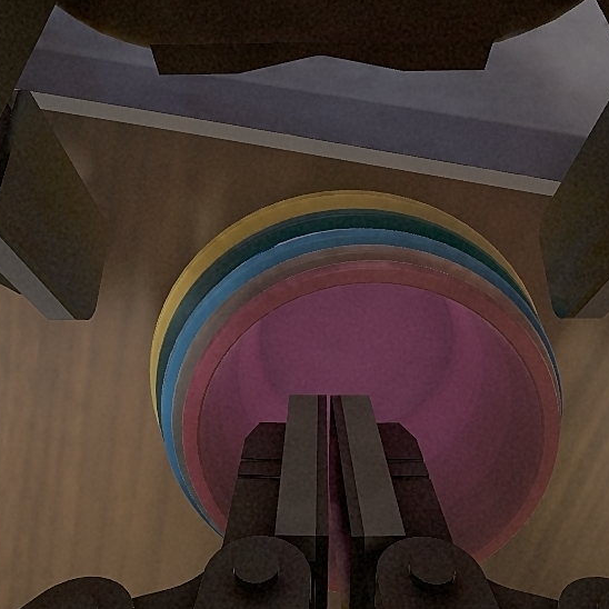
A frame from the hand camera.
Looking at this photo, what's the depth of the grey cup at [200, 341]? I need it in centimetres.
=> The depth is 11.0 centimetres.
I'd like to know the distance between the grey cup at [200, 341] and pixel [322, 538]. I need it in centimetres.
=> It comes to 4.8 centimetres.
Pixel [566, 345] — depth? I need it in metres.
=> Around 0.172 metres.
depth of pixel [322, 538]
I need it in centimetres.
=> 7.4 centimetres.
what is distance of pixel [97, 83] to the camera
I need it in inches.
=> It's roughly 4.2 inches from the lens.
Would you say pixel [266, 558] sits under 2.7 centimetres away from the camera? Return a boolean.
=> false
